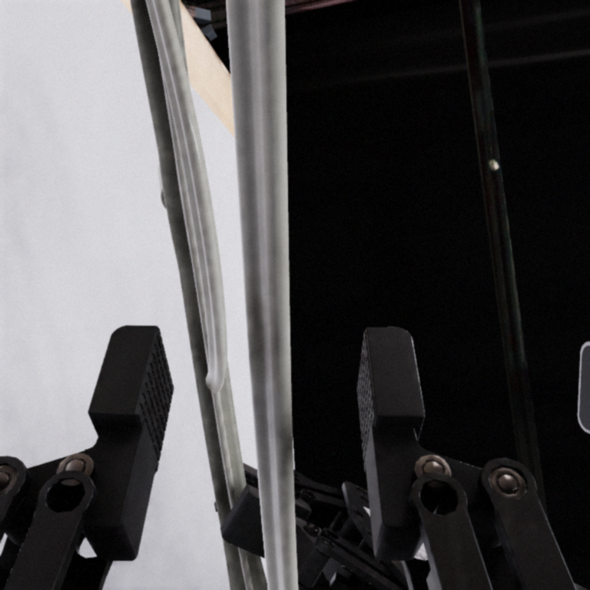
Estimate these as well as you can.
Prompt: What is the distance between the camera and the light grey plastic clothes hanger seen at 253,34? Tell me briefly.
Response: Somewhere near 6.9 cm.

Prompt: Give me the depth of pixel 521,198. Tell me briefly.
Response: Somewhere near 160.1 cm.

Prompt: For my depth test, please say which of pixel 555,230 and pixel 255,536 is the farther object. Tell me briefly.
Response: Pixel 555,230, I'd say.

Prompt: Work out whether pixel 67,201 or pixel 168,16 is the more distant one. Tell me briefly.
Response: pixel 67,201

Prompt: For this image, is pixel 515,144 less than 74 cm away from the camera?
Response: no

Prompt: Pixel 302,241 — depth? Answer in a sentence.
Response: That's 171.5 cm.

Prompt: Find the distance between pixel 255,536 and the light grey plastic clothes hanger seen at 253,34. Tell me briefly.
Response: ~17.6 cm

